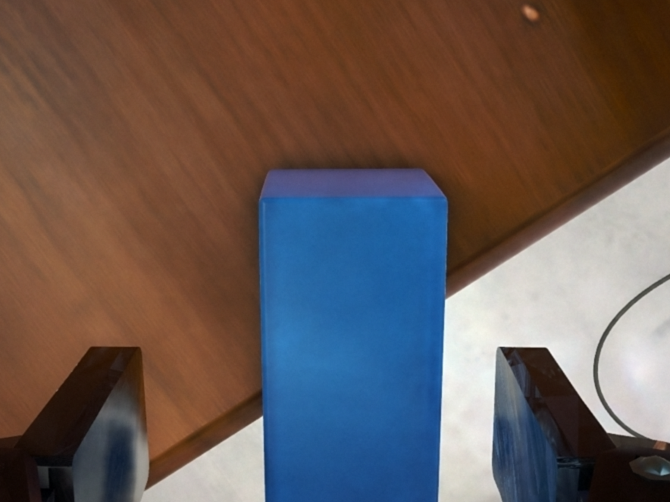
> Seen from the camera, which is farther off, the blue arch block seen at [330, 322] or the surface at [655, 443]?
the blue arch block seen at [330, 322]
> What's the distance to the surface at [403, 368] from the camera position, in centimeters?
13.9 centimeters
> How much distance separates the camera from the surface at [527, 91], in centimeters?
15.7 centimeters
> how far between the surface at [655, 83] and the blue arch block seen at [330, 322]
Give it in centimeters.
7.4 centimeters
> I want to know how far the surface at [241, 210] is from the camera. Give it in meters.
0.163 meters
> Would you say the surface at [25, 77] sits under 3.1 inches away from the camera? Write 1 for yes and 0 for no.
0
